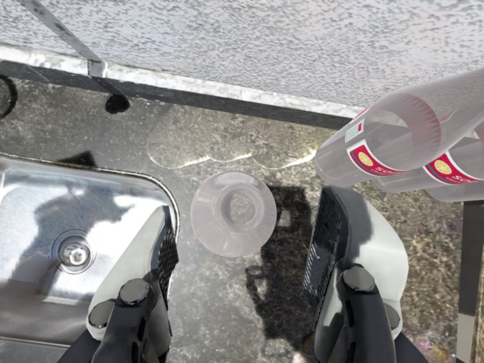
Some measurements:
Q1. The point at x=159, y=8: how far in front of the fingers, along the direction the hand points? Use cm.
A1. 23.8

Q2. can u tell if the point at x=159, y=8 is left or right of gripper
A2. left

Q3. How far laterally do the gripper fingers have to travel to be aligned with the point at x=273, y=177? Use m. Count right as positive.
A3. 0.051

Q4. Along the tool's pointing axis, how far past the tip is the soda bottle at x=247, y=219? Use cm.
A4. 23.5

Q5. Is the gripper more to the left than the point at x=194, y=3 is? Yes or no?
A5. no

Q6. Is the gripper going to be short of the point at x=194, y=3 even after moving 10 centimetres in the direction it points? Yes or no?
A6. yes

